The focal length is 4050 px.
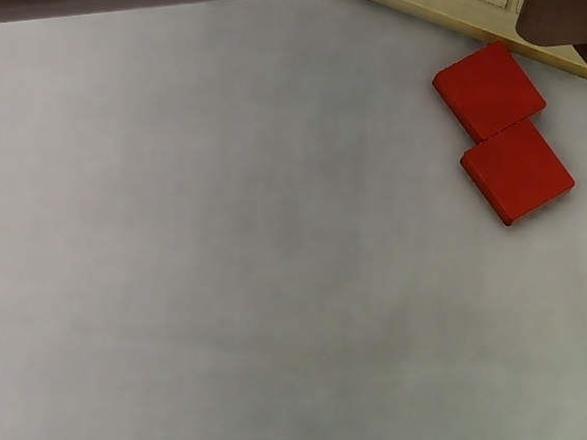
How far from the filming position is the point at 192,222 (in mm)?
1170

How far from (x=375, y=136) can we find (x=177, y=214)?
6.8 cm

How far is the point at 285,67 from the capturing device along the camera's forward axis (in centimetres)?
120.0

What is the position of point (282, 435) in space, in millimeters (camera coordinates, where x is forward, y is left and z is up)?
(1148, 3, -61)

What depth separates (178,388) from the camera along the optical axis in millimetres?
1146

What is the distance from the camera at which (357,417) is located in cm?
115.6

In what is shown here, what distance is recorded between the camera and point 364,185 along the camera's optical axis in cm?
118.9

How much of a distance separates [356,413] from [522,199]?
0.09 metres

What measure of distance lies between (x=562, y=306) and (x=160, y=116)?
0.13m

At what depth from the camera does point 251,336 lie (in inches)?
45.64

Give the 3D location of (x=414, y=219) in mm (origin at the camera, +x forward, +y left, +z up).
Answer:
(1189, -36, 0)

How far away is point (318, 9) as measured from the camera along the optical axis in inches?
47.68

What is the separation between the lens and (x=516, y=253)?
1.19 meters

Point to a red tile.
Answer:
[505, 92]

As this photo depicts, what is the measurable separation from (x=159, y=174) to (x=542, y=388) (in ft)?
0.42
